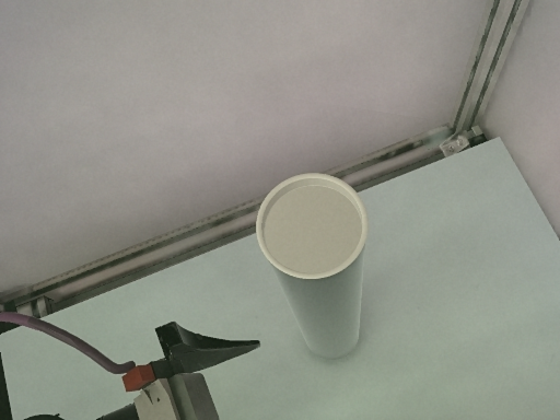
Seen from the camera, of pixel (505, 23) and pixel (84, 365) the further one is pixel (84, 365).
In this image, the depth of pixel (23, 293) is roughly 84.9 cm.
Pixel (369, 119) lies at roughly 77.1 cm from the camera.
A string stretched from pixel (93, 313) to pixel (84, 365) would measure 6.7 cm.
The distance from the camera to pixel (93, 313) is 77.1 cm.
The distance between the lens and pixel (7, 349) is 76.6 cm.
